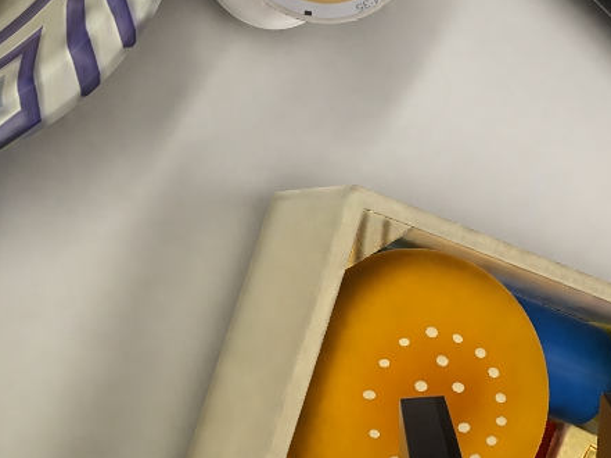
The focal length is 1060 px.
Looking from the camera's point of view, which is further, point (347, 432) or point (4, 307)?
point (4, 307)

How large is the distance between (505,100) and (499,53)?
0.54 inches

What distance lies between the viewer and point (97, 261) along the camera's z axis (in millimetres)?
276

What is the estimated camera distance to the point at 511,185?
312mm

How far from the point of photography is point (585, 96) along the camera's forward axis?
320mm

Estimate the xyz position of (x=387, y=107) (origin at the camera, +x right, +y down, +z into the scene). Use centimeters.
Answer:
(2.3, -3.4, 30.0)

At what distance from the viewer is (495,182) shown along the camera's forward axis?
31.0 cm

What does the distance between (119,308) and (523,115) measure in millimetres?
130

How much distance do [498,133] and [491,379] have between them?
91 mm

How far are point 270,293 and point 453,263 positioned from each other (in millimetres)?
45

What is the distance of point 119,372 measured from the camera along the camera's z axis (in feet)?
0.910

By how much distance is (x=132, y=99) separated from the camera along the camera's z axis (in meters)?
0.278

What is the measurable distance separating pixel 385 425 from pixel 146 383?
0.072m

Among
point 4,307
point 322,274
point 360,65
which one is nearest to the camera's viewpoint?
point 322,274

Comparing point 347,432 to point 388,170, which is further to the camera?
point 388,170

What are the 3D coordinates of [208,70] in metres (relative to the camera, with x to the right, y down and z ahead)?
(-0.025, -0.042, 0.284)

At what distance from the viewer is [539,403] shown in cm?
25.4

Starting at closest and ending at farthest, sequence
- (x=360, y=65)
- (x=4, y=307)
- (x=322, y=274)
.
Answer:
(x=322, y=274) → (x=4, y=307) → (x=360, y=65)

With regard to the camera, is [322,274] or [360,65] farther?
[360,65]

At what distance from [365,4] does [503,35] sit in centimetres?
7.6

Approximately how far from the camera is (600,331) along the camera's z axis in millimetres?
292

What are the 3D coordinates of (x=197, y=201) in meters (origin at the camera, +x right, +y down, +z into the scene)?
(-0.028, -0.007, 0.284)

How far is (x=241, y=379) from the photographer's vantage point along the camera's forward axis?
259 millimetres
